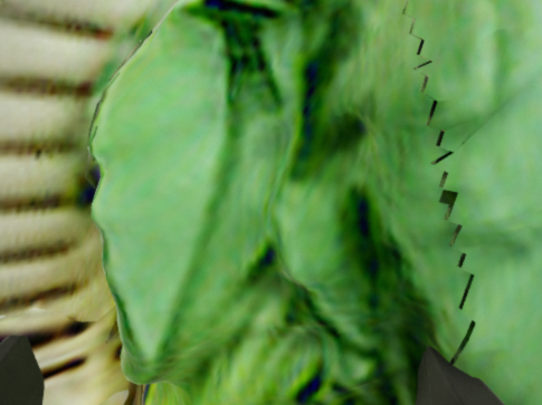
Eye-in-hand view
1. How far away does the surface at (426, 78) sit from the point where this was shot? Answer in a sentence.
The depth of the surface at (426, 78) is 8.5 centimetres.
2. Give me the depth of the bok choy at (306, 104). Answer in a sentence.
The camera is separated from the bok choy at (306, 104) by 10.6 centimetres.
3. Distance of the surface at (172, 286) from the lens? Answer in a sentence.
The surface at (172, 286) has a depth from the camera of 9.9 centimetres.
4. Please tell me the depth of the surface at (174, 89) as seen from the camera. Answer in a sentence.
The distance between the lens and the surface at (174, 89) is 10.3 centimetres.
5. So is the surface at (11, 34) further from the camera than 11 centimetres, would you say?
No.
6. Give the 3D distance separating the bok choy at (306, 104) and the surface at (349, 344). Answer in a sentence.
The Euclidean distance from the bok choy at (306, 104) to the surface at (349, 344) measures 4.3 centimetres.
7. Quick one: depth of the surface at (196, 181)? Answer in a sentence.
The photo places the surface at (196, 181) at a depth of 10.1 centimetres.
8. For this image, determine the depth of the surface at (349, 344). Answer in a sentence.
The surface at (349, 344) is at a depth of 9.9 centimetres.
